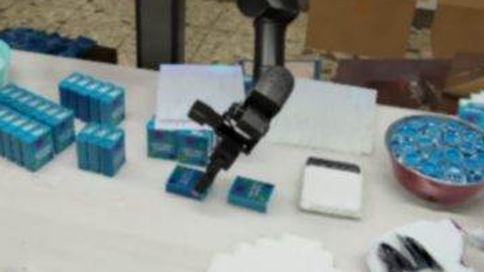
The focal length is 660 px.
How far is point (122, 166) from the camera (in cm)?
176.3
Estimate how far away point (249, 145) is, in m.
1.548
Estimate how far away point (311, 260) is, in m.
1.392
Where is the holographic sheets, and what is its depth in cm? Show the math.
Position in the image: (342, 126)
Edge pixels: (288, 109), (374, 120)
Size in the image = √((374 − 288)² + (120 − 109)²) = 87 px
Actual size ≈ 25.1 cm
Distance = focal length × actual size ÷ size in the image = 660 × 25.1 ÷ 87 = 190.4 cm
